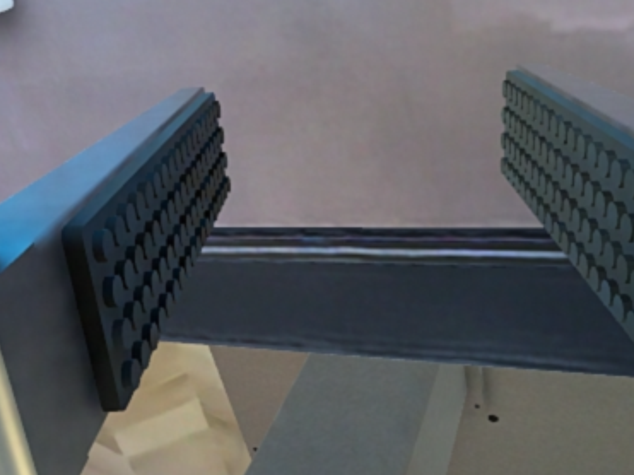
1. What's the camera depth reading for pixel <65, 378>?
Depth: 6.2cm.
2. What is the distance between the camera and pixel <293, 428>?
Around 62.3cm.
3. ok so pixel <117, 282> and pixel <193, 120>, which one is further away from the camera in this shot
It would be pixel <193, 120>.
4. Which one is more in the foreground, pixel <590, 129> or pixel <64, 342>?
The nearer one is pixel <64, 342>.
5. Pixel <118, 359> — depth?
7.0cm, roughly.
